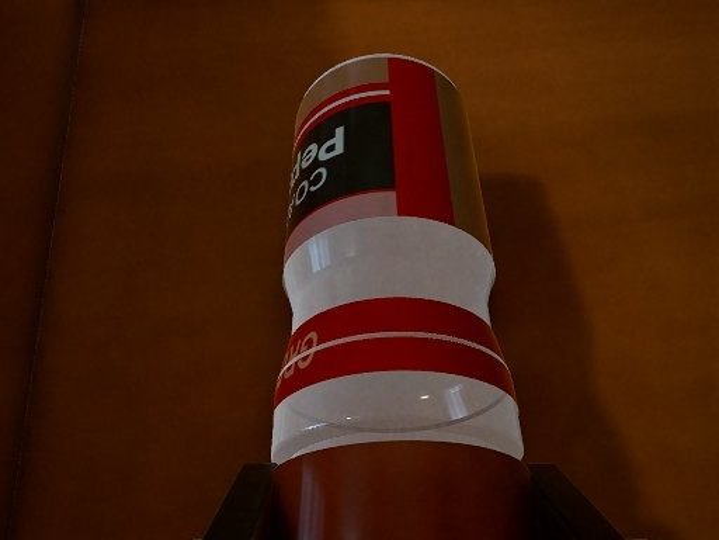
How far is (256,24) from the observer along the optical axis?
24.0cm

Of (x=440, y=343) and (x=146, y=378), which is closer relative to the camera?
(x=440, y=343)

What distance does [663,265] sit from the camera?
18.6cm

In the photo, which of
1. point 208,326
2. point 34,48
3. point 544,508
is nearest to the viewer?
point 544,508

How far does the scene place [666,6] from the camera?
24.8 centimetres

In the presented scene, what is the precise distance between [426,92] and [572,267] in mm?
77

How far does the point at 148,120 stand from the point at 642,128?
0.186 m

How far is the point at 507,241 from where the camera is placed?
0.190 m

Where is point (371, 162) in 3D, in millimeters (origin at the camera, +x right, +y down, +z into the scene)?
(3, -25, 133)

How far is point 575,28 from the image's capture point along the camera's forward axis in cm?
24.0

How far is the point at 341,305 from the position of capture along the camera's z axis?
11.6 centimetres

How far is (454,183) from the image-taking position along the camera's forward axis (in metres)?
0.135

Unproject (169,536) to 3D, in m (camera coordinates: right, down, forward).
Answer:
(-0.049, 0.068, 0.146)

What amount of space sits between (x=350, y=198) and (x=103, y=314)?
0.095 metres

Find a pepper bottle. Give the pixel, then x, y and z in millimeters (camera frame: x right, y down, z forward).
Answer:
(412, 238), at (11, -7, 122)

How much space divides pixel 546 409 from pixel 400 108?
0.306 ft

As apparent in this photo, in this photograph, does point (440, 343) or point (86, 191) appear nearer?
point (440, 343)

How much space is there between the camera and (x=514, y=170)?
0.204m
